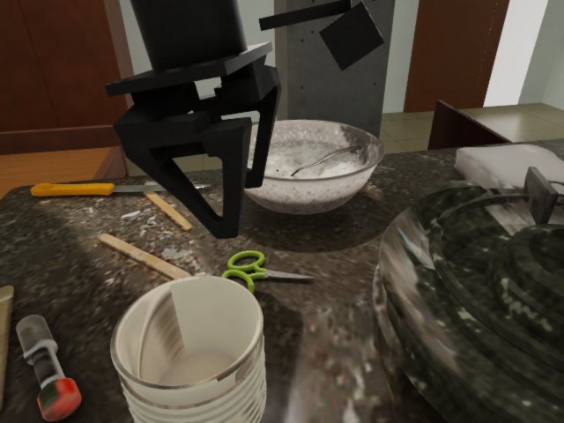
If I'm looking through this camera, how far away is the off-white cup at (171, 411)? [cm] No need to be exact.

14

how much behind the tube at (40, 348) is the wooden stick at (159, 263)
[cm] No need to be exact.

9

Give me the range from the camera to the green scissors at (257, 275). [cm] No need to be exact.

32

